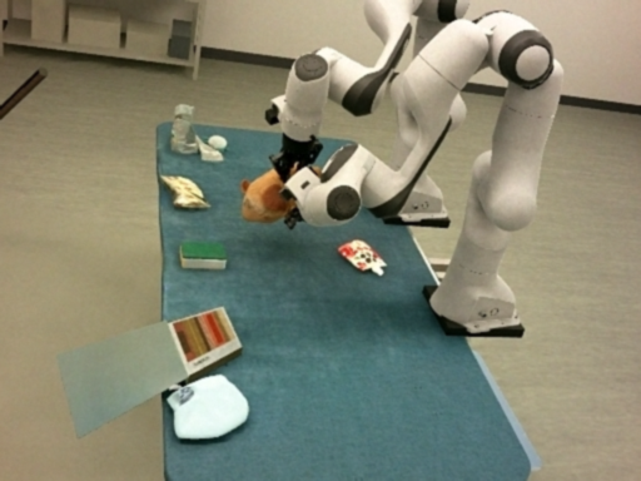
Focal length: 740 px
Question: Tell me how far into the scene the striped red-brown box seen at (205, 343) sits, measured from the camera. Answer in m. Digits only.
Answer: 1.50

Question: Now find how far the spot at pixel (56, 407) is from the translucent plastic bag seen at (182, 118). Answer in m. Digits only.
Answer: 0.97

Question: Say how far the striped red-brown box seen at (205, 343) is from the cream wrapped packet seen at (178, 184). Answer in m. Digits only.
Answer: 0.68

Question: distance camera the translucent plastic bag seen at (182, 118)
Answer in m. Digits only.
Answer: 2.20

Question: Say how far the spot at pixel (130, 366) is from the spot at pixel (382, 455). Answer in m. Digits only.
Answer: 0.50

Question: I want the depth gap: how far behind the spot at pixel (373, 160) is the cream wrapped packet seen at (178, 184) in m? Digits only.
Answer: 0.54

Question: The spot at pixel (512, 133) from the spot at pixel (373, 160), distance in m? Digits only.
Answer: 0.29

